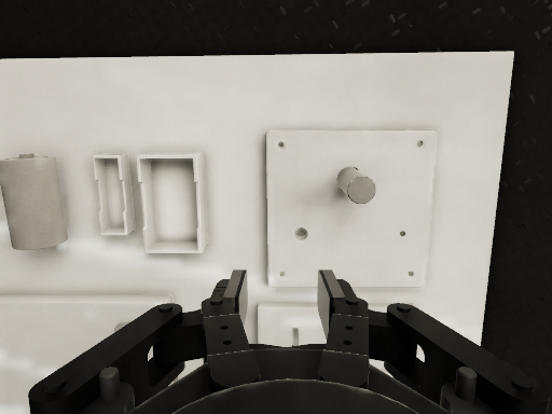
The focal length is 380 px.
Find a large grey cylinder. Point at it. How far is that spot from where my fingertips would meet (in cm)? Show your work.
Where the fingertips would meet: pixel (282, 292), depth ≈ 18.9 cm
Large grey cylinder: pixel (38, 188), depth ≈ 24.0 cm
Forward = object depth − fingertip depth = 24.0 − 18.9 = 5.1 cm
Right of the fingertips ≈ -15.3 cm
Down from the fingertips ≈ -5.4 cm
Straight-line distance = √(forward² + right² + down²) = √(5.1² + (-15.3)² + (-5.4)²) = 17.0 cm
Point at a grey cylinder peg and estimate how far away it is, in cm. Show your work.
Position in the image: (355, 184)
Edges: (346, 195), (365, 175)
Span in the image = √((365 − 346)² + (195 − 175)²) = 28 px
Actual span ≈ 1.5 cm
Depth = focal length × actual span ÷ span in the image = 380 × 1.5 ÷ 28 = 20.4 cm
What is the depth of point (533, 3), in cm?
24.2
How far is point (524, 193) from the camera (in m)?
0.267
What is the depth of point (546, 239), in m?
0.273
